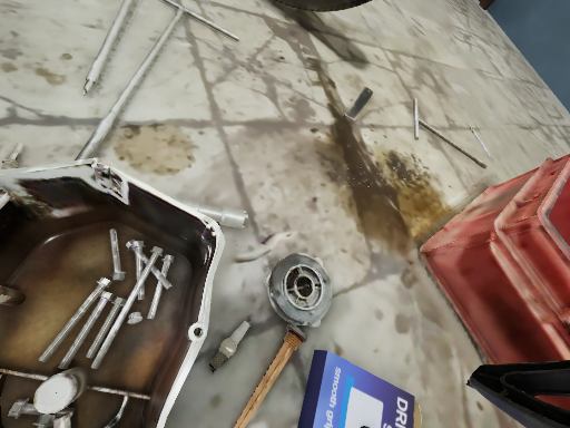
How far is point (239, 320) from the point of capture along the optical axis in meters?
0.280

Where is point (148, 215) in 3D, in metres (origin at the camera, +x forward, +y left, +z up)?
(0.232, 0.125, -0.002)

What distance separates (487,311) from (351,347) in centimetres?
24.4

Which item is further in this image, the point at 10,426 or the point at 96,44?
the point at 96,44

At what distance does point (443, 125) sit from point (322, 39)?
16.11 inches

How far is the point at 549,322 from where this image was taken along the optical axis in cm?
33.9

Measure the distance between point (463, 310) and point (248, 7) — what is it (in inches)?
28.08

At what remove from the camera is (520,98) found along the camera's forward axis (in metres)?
1.199

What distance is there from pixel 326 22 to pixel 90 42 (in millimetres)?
555

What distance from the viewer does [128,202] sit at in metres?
0.225

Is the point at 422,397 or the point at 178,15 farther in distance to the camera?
the point at 178,15

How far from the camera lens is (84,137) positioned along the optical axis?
0.286 m

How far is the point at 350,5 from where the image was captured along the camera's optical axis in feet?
1.675

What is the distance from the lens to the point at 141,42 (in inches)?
14.74

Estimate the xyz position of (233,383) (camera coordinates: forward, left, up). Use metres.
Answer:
(0.254, 0.052, -0.171)

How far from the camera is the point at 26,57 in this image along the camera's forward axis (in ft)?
0.966

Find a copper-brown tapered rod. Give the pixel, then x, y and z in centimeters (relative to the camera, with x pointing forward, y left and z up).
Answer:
(285, 349), at (27.6, -0.1, -14.8)

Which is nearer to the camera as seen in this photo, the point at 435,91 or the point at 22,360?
the point at 22,360
